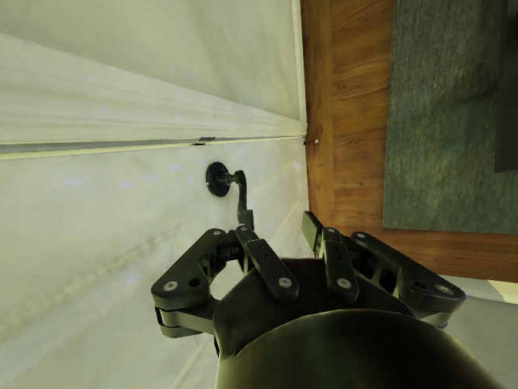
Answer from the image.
Before grasping the surface at 164,156, what lateral and vertical alignment move is needed (millimeters)? Return JSON. Positive means left and up.
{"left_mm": 139, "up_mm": 52}
From the tips of the fingers, how far is it to the surface at 74,92 (millimeters)? Return JSON.
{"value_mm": 203}
Robot, is the surface at 268,188 under 200 mm from your finger tips? Return JSON.
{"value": false}
How far is the surface at 164,156 from where the picture was taken (millimeters)? Return JSON.
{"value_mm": 229}
